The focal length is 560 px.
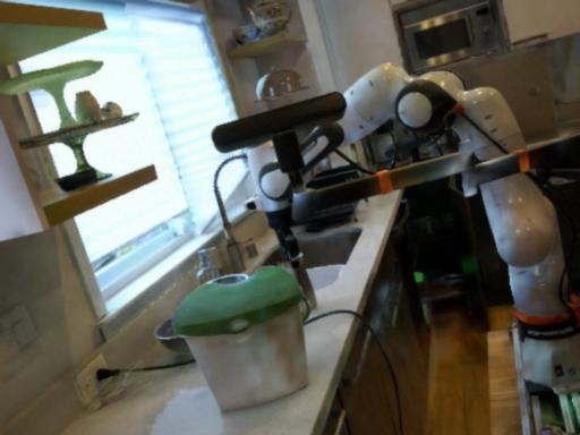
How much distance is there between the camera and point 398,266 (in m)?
2.41

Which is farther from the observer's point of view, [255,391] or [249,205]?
[249,205]

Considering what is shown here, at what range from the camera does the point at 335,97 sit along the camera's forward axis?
70.2 centimetres

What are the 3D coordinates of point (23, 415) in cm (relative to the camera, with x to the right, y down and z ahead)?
(-57.1, 42.3, 120.4)

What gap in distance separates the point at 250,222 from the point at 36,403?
4.701 feet

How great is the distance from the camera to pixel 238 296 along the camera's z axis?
1.17m

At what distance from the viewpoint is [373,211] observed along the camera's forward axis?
2551 millimetres

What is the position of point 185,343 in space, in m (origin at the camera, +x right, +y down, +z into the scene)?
(-0.276, 0.333, 1.485)

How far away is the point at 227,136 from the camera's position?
0.69 m

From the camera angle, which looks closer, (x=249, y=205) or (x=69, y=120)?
(x=69, y=120)

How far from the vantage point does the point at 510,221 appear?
42.09 inches

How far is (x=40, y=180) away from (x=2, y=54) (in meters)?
0.32

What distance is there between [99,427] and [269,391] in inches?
16.51

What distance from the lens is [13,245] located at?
4.236 ft

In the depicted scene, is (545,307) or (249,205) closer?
(545,307)

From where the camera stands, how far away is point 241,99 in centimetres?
281.8

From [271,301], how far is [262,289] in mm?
66
